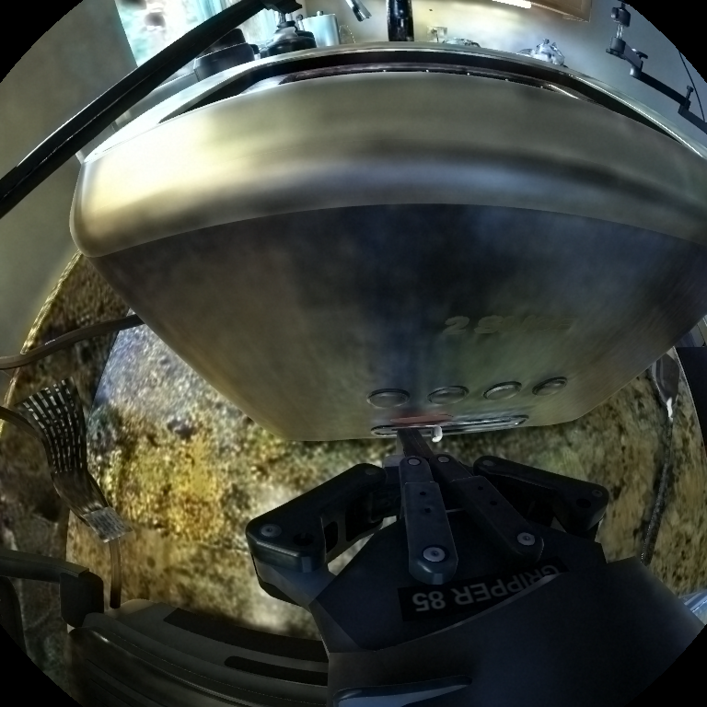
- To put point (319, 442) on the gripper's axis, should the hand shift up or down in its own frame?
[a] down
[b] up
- a
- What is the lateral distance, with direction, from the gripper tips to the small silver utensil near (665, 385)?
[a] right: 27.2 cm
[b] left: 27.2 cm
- a
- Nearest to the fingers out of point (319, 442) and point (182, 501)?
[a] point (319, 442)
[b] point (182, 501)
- a
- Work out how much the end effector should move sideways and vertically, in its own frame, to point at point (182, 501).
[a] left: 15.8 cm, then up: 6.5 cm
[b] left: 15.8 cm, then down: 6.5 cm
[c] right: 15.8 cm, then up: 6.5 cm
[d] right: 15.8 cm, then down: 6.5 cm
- b
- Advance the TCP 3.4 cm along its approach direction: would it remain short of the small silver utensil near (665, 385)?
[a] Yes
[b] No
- b
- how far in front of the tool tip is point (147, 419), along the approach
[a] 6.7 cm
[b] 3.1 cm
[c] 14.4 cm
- a
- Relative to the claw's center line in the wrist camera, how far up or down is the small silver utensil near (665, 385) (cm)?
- Up: 1.6 cm
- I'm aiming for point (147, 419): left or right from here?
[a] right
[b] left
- b
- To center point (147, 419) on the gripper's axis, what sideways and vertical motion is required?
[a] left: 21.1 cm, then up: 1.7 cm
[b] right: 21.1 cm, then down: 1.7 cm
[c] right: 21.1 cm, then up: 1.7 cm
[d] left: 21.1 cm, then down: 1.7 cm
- d
